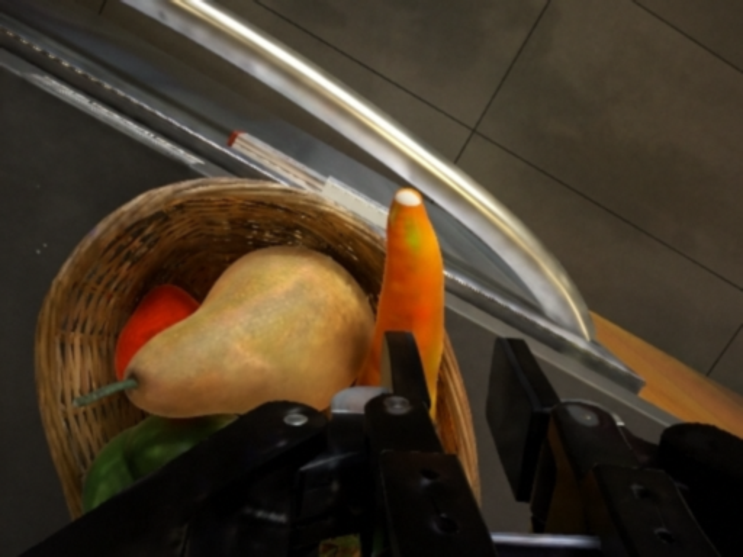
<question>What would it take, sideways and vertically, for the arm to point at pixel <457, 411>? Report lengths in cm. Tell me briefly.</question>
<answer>1.6 cm right and 5.1 cm down should do it.</answer>
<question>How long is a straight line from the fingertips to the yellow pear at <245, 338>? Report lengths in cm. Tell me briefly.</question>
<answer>About 7.8 cm from the yellow pear at <245, 338>.</answer>
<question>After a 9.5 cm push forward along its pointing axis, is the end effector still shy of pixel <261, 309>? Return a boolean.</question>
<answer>False</answer>
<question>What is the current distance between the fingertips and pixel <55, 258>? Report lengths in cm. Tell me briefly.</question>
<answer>About 20.9 cm from pixel <55, 258>.</answer>
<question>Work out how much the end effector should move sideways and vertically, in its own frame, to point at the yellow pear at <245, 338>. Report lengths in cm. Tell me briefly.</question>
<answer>Move the gripper 5.7 cm left and 1.1 cm down.</answer>
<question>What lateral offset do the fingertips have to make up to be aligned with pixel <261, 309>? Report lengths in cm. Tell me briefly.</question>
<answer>Looks like 5.3 cm left.</answer>
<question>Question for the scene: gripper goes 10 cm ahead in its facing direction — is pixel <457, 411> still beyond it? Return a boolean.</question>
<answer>False</answer>
